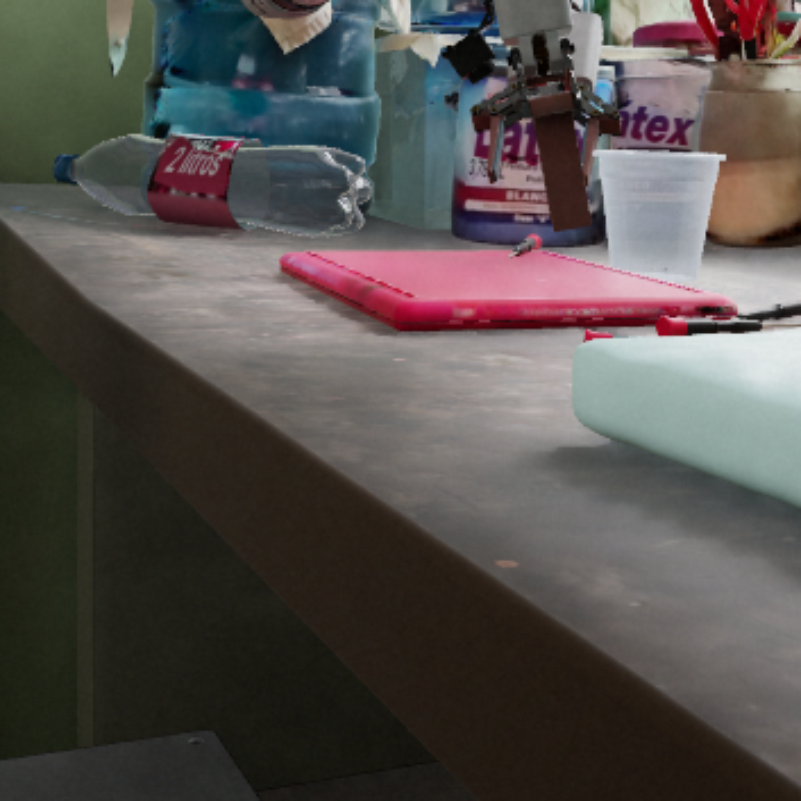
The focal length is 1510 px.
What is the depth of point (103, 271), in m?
1.221
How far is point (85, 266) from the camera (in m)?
1.240
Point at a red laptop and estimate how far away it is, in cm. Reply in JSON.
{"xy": [420, 291], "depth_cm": 101.4}
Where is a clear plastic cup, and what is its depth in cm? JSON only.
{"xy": [650, 243], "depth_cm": 128.1}
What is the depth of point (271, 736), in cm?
203.8
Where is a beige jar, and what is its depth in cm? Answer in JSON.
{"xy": [772, 191], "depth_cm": 156.2}
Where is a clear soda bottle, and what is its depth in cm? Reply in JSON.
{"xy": [332, 191], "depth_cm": 149.8}
